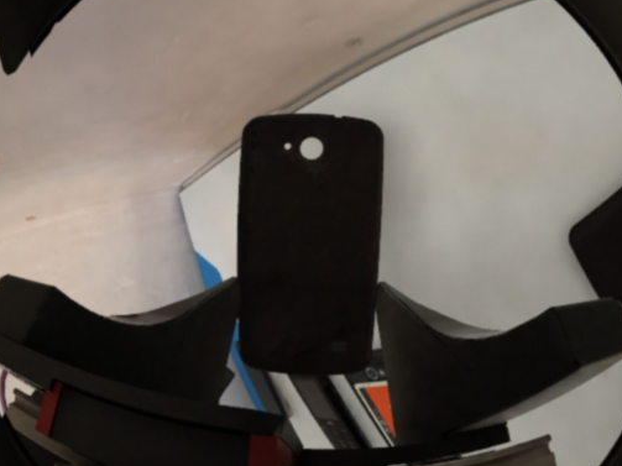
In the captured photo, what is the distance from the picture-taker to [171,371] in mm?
76

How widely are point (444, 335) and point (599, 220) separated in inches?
3.98

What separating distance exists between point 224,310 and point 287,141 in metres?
0.085

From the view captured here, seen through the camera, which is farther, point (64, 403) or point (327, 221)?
point (327, 221)

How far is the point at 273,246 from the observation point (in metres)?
0.151

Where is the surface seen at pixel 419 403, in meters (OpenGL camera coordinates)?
(0.033, -0.054, -0.081)

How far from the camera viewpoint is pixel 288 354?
0.509 ft

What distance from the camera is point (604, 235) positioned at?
9.1cm

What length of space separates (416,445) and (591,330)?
0.053 meters

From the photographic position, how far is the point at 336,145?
14.6cm

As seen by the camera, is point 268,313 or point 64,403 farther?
point 268,313

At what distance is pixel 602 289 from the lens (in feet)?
0.312

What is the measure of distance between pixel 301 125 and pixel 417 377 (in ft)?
0.403

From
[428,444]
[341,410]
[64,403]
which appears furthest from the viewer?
[341,410]

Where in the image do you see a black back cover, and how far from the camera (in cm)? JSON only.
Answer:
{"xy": [336, 207], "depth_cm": 14.8}

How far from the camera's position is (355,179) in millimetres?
147

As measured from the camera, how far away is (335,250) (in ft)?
0.492

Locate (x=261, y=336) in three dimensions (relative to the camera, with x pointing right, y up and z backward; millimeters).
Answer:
(-27, -55, -155)
